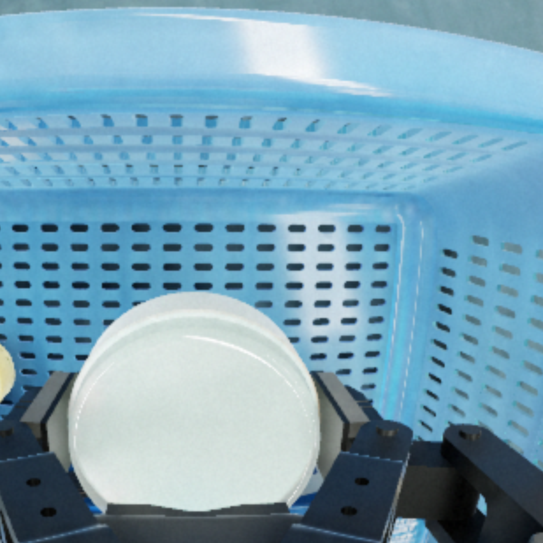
**How far away does pixel (37,366) sit from the point where this was shot?**
19.4 cm

**Distance of pixel (102,34) from the lens?**
8.2 cm

**Pixel (434,18) is how far from pixel (37,366)?**
22.3 cm

**Give me the range from the camera to pixel (195,83).**
8.7 cm

**What distance is there between pixel (443,115) and pixel (445,297)?**
11.2 cm

**Given 20 cm, is pixel (443,115) nearer the camera than that? Answer yes or no.**
yes

